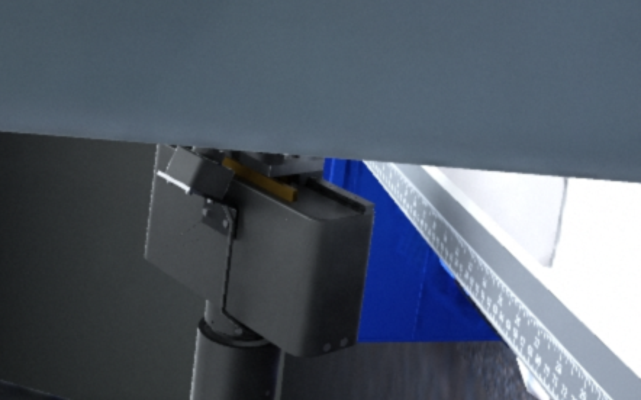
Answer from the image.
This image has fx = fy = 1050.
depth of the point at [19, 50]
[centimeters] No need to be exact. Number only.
11

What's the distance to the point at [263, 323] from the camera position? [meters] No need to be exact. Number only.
0.54

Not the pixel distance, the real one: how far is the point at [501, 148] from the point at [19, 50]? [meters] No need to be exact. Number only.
0.05

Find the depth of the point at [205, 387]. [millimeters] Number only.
582

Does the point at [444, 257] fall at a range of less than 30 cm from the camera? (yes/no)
no

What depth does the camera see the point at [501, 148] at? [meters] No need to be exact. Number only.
0.12

